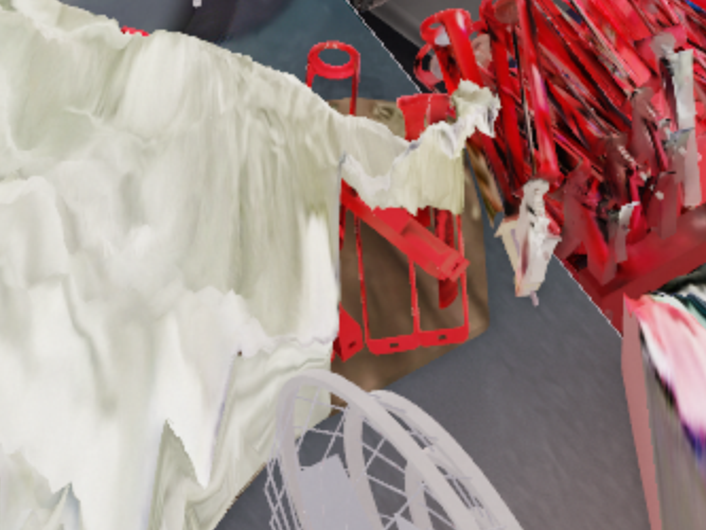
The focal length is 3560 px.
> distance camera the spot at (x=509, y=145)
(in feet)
Roughly 12.0 ft
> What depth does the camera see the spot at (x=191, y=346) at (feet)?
Roughly 11.0 ft
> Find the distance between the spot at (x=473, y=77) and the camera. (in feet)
Roughly 12.0 ft
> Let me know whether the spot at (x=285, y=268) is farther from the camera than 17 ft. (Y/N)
N
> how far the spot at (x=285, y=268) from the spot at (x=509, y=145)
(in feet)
Roughly 1.1 ft
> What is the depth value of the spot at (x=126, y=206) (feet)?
Roughly 11.3 ft
